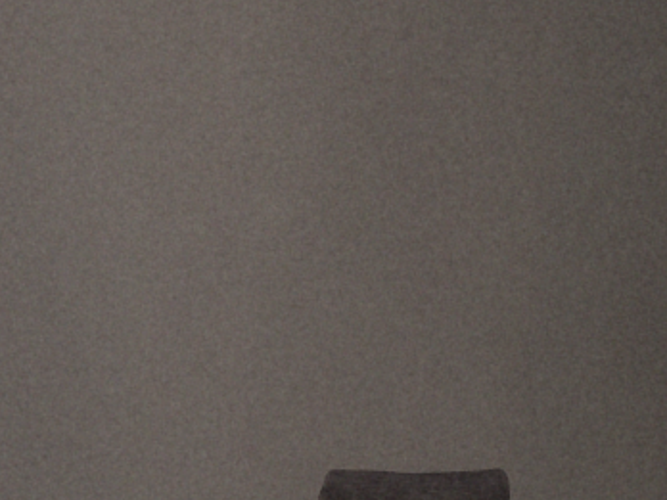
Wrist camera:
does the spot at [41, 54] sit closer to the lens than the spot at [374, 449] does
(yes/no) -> no
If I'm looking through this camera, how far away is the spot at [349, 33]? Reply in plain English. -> The camera is 34.4 centimeters from the spot at [349, 33].
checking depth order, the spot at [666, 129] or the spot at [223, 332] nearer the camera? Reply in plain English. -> Looks like the spot at [666, 129].
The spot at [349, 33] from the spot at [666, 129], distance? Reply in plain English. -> ~9.4 centimeters
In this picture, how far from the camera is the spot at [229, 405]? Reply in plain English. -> 40.9 centimeters from the camera.
